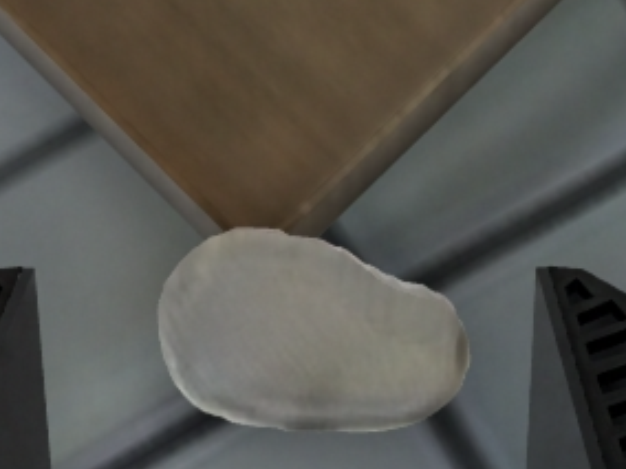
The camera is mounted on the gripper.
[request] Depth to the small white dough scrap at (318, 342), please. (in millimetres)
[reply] Approx. 170 mm.
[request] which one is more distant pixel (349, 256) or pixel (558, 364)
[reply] Pixel (349, 256).
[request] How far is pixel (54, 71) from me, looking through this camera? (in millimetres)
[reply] Approx. 182 mm.
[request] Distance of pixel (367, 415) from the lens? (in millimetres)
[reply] Approx. 176 mm.
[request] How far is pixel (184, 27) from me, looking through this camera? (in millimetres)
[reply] Approx. 176 mm.
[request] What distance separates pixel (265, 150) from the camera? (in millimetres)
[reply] Approx. 173 mm.
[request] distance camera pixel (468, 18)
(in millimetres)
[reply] Approx. 175 mm.
